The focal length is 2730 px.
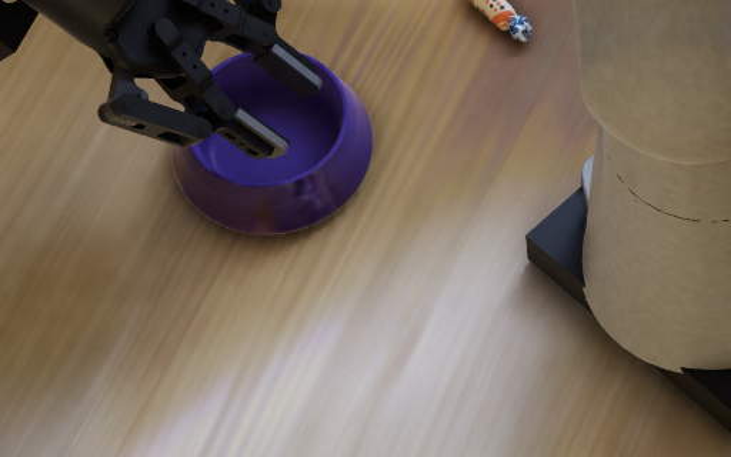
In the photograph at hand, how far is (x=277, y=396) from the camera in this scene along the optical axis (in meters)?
1.55

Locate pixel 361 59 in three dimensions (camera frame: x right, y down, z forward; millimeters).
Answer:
(-2, -103, 1666)

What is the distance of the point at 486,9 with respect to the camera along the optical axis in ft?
5.45

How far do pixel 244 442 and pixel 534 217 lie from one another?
0.713ft

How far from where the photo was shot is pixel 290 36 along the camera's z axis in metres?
1.68

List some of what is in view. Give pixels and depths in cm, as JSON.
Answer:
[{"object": "candy", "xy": [490, 7], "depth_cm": 165.9}]

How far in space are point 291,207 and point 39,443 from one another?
20.0cm

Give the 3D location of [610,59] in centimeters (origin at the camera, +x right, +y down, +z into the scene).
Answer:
(10.6, -7.4, 118.6)

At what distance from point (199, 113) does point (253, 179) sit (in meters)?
0.11

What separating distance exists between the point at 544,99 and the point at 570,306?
14.3 centimetres

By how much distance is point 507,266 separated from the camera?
5.194 ft

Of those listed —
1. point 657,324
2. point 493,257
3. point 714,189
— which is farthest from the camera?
point 493,257

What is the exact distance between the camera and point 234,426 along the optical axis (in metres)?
1.55

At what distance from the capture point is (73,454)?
1548 mm

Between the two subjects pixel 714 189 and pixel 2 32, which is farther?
pixel 2 32

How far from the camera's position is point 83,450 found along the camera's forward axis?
5.081ft

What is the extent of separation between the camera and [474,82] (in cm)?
165.0

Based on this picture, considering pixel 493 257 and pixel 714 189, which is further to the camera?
pixel 493 257
